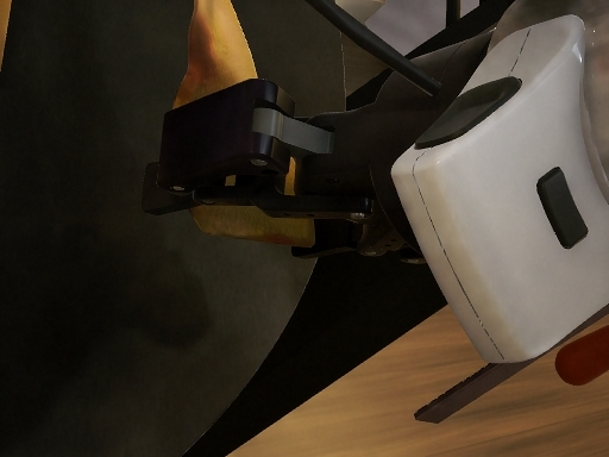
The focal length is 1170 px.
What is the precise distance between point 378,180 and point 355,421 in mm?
1454

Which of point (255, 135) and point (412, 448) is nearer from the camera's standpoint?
point (255, 135)

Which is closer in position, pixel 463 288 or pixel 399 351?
pixel 463 288

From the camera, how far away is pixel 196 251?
56.0cm

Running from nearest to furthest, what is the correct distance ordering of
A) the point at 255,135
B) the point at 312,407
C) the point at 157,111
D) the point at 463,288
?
the point at 463,288
the point at 255,135
the point at 157,111
the point at 312,407

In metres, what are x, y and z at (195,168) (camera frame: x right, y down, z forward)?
(-0.037, -0.020, 0.397)

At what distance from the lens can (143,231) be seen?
543mm

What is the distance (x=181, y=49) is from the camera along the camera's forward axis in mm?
642

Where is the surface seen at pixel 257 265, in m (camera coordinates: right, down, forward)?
(-0.023, 0.019, 0.585)

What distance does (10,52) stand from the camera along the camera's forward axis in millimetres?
547

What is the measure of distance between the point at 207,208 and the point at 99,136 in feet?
0.39

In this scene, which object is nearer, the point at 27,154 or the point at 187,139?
the point at 187,139

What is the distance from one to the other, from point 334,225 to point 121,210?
0.11 metres

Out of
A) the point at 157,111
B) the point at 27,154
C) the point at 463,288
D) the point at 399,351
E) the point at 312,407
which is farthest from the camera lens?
the point at 399,351

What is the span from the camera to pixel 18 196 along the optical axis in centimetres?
50.2

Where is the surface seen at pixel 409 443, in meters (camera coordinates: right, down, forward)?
(0.167, 0.341, 1.863)

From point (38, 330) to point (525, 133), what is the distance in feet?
0.79

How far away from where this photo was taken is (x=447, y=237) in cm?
29.9

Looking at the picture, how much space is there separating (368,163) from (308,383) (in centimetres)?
62.8

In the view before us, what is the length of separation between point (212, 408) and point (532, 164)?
0.25 meters

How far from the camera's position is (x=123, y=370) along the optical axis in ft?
1.60

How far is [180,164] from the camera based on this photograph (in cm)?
40.5

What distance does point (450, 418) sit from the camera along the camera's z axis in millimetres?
1973
